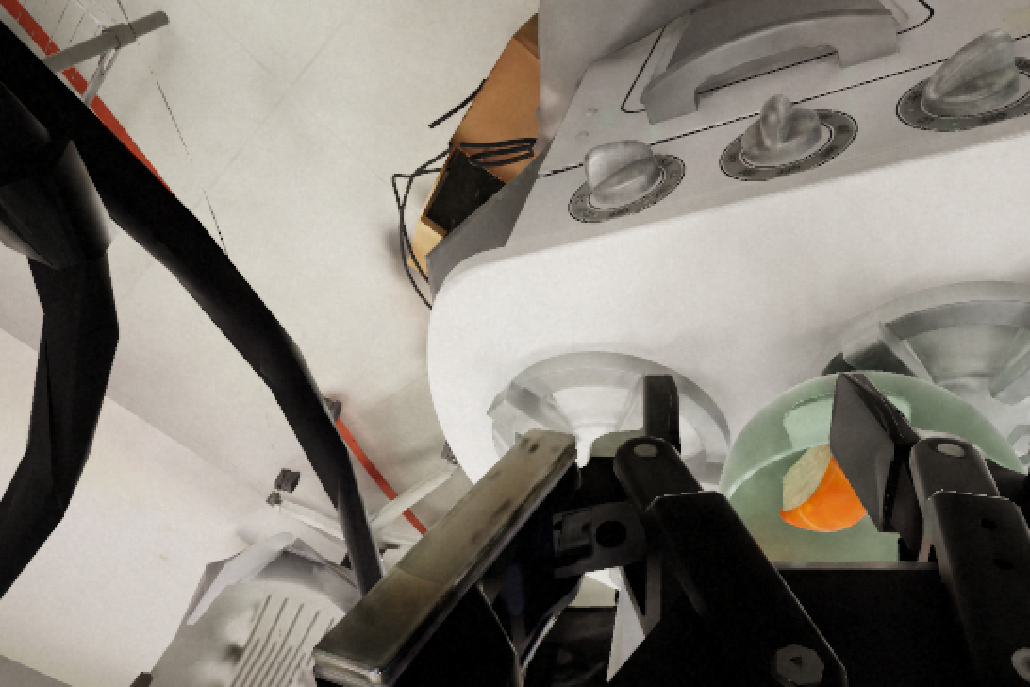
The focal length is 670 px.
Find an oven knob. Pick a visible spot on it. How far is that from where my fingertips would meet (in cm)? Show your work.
Where the fingertips would meet: at (749, 403), depth ~ 17.2 cm
Oven knob: at (991, 82), depth ~ 25.4 cm
Ahead = object depth - fingertip depth = 25.4 - 17.2 = 8.2 cm
Right of the fingertips ~ 11.0 cm
Down from the fingertips ~ -11.7 cm
Total distance = sqrt(ahead**2 + right**2 + down**2) = sqrt(8.2**2 + 11.0**2 + (-11.7)**2) = 18.0 cm
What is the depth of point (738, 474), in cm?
25.3
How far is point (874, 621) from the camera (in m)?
0.087
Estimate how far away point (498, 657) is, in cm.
8.1
